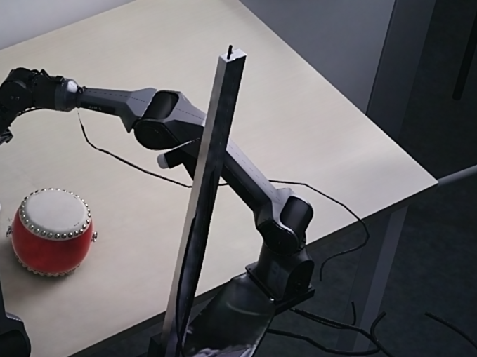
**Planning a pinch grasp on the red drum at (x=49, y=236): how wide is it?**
0.14 m.

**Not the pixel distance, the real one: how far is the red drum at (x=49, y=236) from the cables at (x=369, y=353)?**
0.59 m.

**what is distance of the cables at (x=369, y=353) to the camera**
4.49 m.

